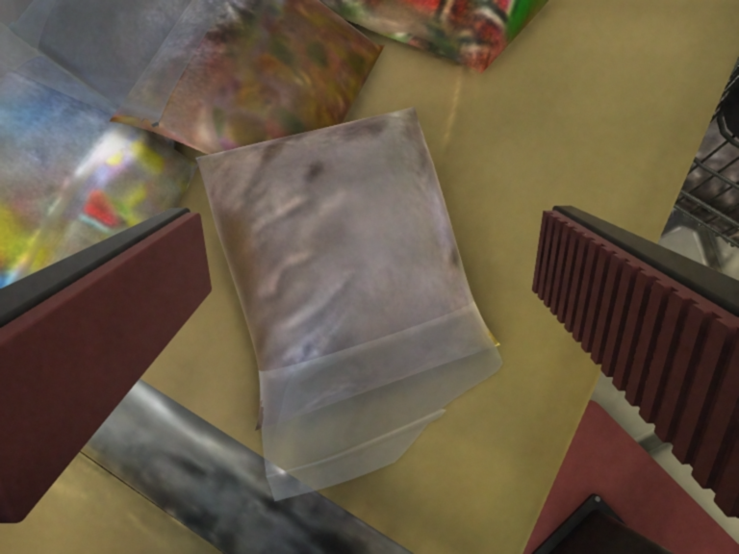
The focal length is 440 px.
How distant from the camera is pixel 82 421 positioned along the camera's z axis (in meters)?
0.063

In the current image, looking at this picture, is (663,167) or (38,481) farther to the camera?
(663,167)

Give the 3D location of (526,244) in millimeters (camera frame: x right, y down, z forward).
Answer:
(85, -18, 239)

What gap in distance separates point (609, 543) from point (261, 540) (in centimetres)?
78.1

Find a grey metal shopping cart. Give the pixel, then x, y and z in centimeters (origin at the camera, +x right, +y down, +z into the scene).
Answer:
[732, 123], at (36.1, -15.3, 43.8)

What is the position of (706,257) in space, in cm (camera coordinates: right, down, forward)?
(81.1, -4.7, 105.9)

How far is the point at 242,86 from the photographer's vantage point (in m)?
0.225

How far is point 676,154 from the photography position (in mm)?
247

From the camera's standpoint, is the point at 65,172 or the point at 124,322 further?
the point at 65,172

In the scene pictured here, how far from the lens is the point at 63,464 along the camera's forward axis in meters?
0.060

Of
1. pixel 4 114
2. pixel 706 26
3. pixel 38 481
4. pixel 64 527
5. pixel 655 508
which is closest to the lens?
pixel 38 481

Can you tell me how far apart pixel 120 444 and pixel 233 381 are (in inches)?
2.69

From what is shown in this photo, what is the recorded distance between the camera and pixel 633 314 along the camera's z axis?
71 mm

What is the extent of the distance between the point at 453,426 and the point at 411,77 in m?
0.204

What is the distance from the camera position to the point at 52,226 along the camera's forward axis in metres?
0.213

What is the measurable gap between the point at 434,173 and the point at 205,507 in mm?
201

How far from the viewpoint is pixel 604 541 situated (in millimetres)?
770

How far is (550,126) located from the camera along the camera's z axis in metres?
0.256
